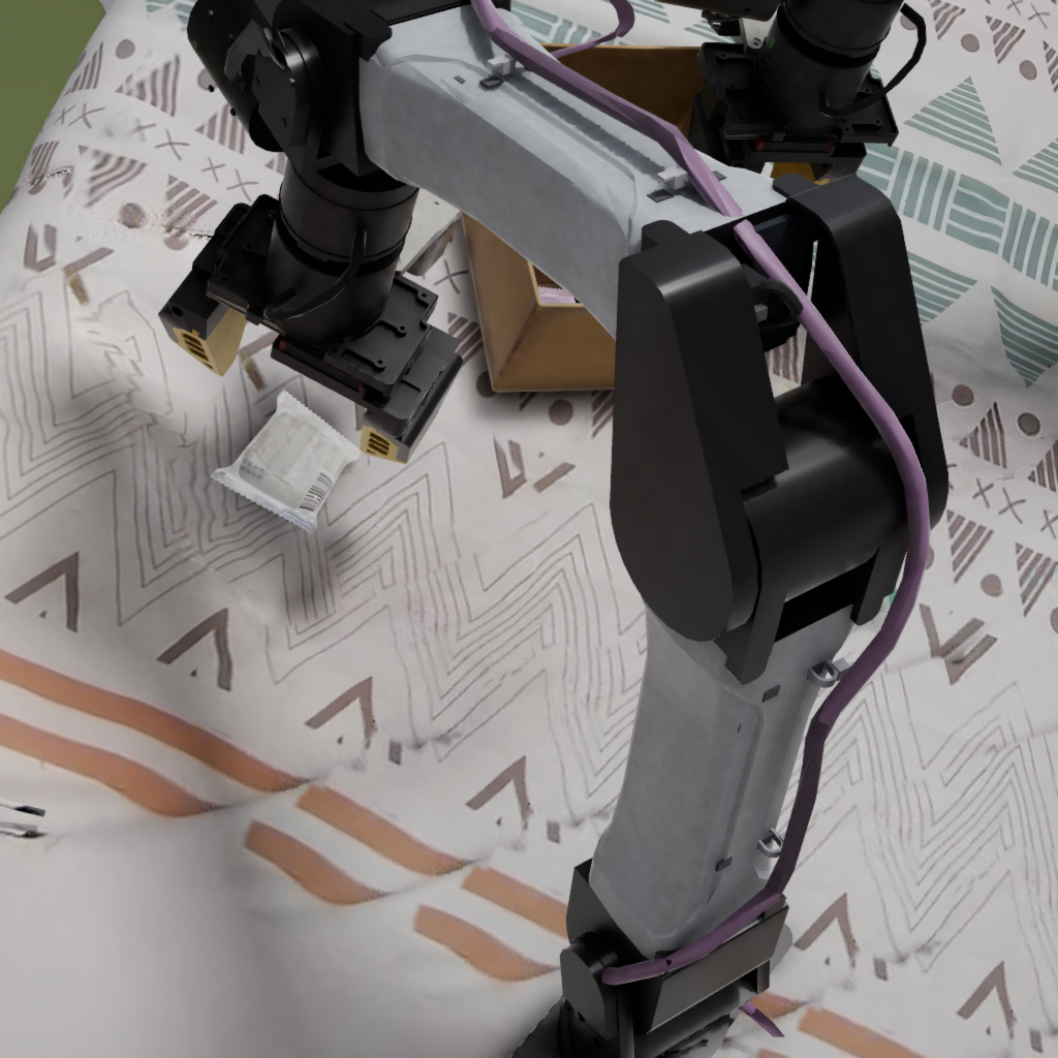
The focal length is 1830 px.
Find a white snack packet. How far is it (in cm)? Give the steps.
Pixel: (289, 453)
Opposite edges: (254, 437), (328, 495)
Apparent span = √((328 - 254)² + (495 - 437)²) = 94 px
Physical span ≈ 5.1 cm
Distance = focal length × physical span / apparent span = 1830 × 5.1 / 94 = 99.3 cm
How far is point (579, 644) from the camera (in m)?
0.974
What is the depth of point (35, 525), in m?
0.918
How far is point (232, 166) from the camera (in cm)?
108.1
